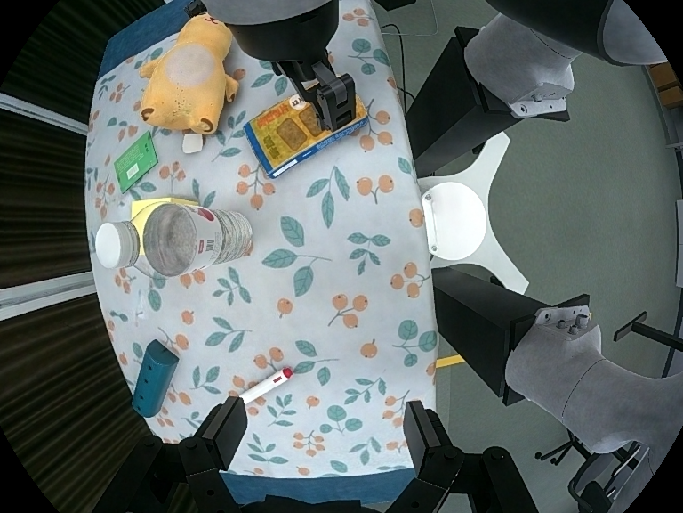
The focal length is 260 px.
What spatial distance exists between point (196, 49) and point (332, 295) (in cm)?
37.9

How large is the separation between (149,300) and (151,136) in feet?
0.884

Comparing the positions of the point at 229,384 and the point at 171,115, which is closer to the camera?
the point at 171,115

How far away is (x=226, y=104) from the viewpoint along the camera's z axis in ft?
1.045

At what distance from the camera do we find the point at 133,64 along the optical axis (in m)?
0.300

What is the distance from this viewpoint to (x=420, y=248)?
1.113 ft

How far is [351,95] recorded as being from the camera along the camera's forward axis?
16.7cm

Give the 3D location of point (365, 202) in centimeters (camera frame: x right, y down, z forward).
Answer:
(3.0, -7.0, 33.4)

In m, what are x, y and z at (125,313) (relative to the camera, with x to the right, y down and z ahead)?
(-0.384, 0.102, 0.350)

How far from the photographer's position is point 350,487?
0.390 m

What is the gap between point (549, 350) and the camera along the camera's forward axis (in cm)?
28.5

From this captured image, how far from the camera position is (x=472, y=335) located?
48.4 cm

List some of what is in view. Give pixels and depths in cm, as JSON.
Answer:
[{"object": "clear water bottle", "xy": [197, 233], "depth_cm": 19.2}, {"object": "teal block", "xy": [150, 373], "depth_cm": 31.7}, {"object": "yellow plush toy", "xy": [191, 102], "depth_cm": 24.8}, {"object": "green packet", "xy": [134, 159], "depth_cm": 32.0}]

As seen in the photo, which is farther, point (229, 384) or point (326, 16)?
point (229, 384)

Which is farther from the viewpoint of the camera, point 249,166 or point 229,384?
point 229,384

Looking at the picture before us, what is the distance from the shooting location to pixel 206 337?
0.353 m

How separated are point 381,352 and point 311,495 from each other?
0.393 m

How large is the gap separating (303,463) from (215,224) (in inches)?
17.48
